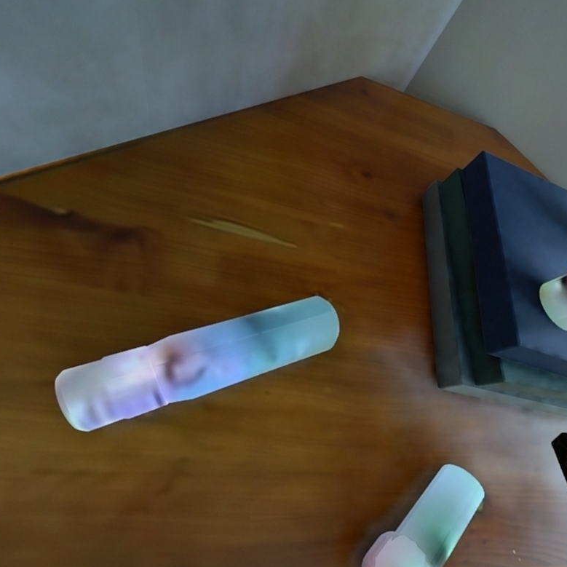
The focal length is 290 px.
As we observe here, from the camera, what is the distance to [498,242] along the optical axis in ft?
0.783

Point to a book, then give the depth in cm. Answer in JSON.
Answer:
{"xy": [447, 367], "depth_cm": 24.3}

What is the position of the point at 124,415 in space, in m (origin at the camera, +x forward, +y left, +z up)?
(0.145, 0.084, -0.070)

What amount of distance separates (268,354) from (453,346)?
168 mm

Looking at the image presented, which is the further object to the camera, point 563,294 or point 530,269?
point 530,269

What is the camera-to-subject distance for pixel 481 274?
0.243 meters

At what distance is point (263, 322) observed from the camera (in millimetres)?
181

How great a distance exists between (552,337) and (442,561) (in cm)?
16.6

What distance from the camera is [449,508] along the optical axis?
175 mm

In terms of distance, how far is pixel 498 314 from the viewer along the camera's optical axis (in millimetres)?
215

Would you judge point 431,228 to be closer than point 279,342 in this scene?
No

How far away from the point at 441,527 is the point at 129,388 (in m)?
0.204

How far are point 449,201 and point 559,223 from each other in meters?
0.094

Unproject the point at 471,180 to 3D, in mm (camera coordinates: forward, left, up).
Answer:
(295, -180, 97)

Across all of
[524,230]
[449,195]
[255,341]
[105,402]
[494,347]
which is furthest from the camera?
[449,195]

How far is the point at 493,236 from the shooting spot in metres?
0.245

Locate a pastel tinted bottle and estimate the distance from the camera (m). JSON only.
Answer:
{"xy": [106, 394], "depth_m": 0.138}

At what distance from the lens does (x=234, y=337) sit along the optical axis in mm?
170

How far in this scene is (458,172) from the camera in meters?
0.314
